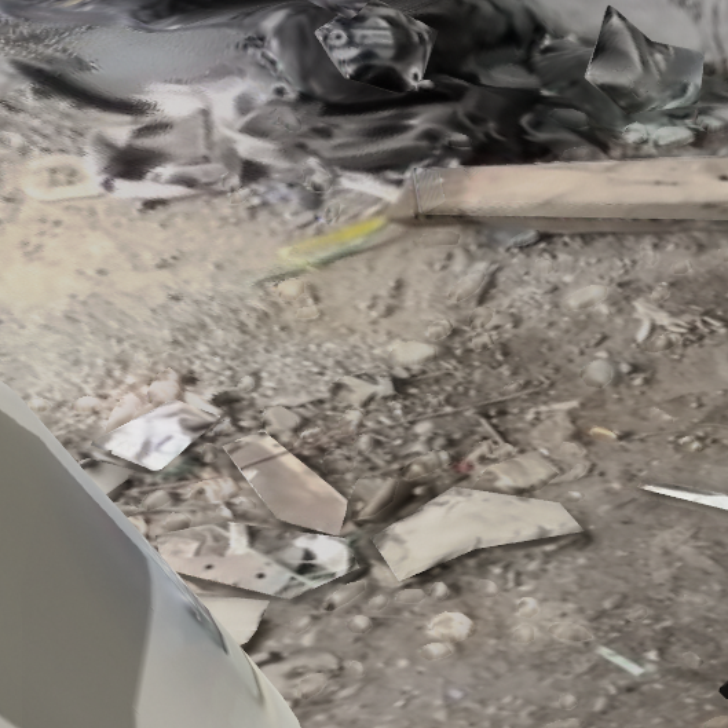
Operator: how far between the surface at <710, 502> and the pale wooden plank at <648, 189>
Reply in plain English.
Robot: Around 55 cm.
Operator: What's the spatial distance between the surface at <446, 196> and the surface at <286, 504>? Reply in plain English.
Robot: Straight line: 52 cm.
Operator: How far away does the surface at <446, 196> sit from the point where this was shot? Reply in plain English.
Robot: 494 cm, roughly.
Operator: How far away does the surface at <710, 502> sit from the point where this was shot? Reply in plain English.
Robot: 448 cm from the camera.
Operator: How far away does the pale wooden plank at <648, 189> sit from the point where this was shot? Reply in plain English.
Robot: Close to 491 cm.
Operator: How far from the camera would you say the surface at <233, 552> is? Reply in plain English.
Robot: 453 cm.
